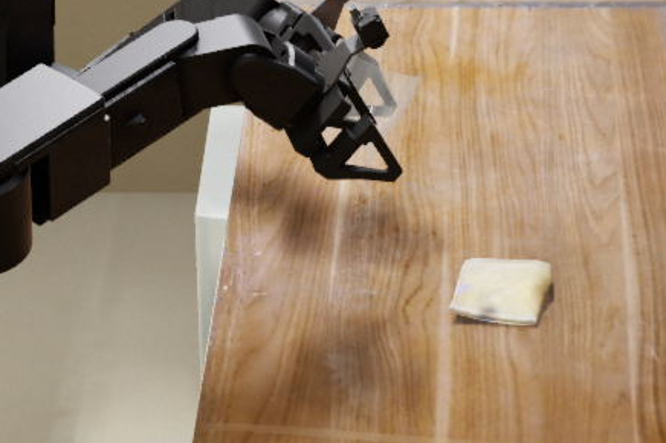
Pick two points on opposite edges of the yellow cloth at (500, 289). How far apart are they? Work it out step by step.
Real size ≈ 8.5 cm
Opposite edges: (456, 285), (546, 294)
Apparent size = √((546 - 456)² + (294 - 285)²) = 90 px
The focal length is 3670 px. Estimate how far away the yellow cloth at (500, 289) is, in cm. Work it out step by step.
Distance from the camera = focal length · real size / apparent size = 3670 · 8.5 / 90 = 346.6 cm
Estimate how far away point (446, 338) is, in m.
3.396
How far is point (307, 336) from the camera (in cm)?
340.7
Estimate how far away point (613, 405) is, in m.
3.271
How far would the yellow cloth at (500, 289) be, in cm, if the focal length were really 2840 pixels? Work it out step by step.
Distance from the camera = focal length · real size / apparent size = 2840 · 8.5 / 90 = 268.2 cm
